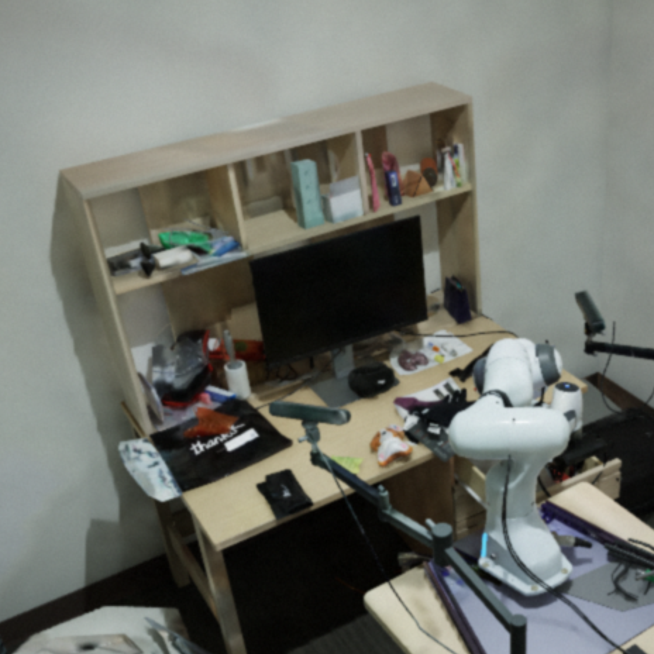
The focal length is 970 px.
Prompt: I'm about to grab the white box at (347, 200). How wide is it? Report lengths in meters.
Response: About 0.12 metres across.

